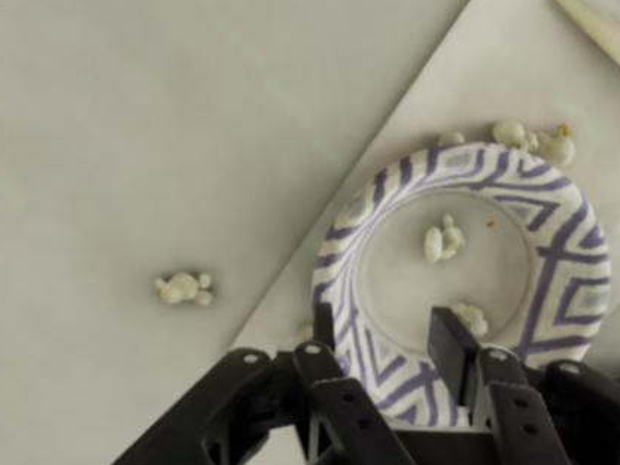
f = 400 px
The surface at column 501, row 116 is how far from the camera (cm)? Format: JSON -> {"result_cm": 21.0}
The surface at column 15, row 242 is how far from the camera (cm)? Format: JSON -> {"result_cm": 22.6}
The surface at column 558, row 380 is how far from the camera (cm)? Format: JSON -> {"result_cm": 11.3}
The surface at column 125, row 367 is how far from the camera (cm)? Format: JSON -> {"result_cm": 24.6}
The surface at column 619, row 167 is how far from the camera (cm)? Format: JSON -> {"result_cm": 21.7}
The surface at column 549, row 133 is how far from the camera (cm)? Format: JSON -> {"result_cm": 21.2}
